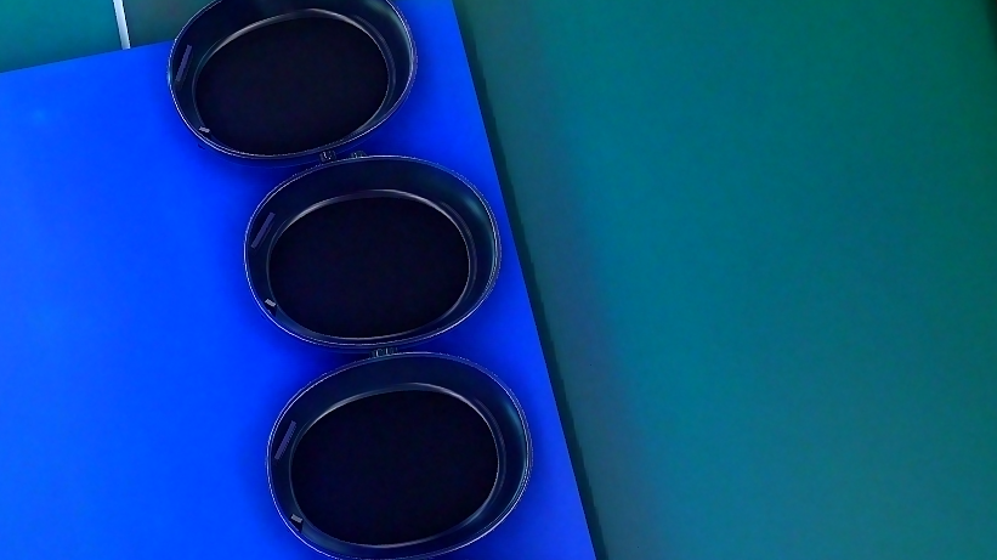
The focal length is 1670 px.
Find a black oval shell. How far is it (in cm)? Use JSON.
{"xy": [294, 39], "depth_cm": 67.5}
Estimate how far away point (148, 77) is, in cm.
66.3
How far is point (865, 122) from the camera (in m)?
0.724
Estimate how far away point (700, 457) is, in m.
0.668
